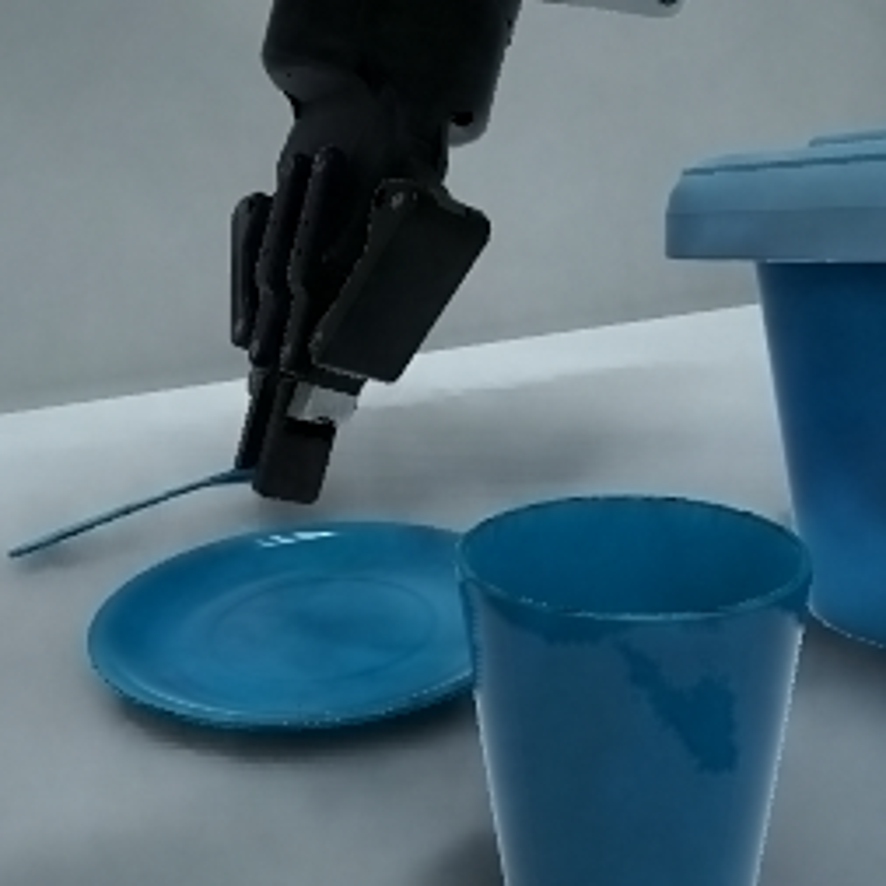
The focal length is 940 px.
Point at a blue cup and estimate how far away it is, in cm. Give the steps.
Location: (590, 709)
Opposite edges: (483, 749), (780, 749)
Size in pixels = 780 - 483 = 297 px
Real size ~ 3.4 cm
Distance from the camera = focal length * real size / size in pixels = 940 * 3.4 / 297 = 10.8 cm
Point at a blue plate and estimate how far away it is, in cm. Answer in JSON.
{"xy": [250, 646], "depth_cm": 20.6}
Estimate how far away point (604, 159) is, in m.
0.686
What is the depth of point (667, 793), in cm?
10.1
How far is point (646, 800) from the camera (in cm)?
10.1
